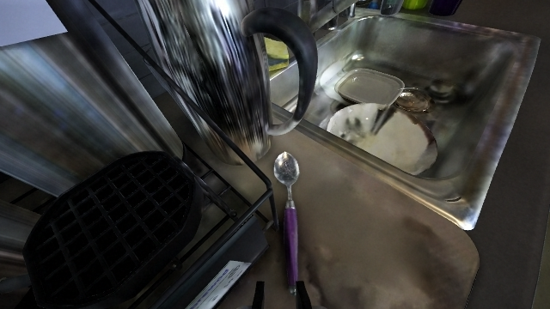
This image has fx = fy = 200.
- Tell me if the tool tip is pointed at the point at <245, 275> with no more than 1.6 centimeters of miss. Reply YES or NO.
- NO
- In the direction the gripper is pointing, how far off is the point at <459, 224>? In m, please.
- Moving straight along its axis, the tool tip reaches the level of the point at <459, 224> after 0.056 meters.
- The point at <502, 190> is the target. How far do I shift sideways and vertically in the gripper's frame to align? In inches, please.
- To line the gripper up with the point at <502, 190> in its own frame, it should move 10.9 inches to the right and 3.1 inches up.
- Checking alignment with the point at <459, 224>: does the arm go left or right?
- The point at <459, 224> is positioned to the gripper's right.
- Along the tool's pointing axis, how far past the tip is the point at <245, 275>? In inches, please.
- Ignoring sideways offset, the point at <245, 275> is ahead of the fingertips along the tool axis by 1.7 inches.
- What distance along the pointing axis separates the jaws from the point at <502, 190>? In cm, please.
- Only counting the approach direction, the point at <502, 190> is forward of the fingertip plane by 7.4 centimeters.
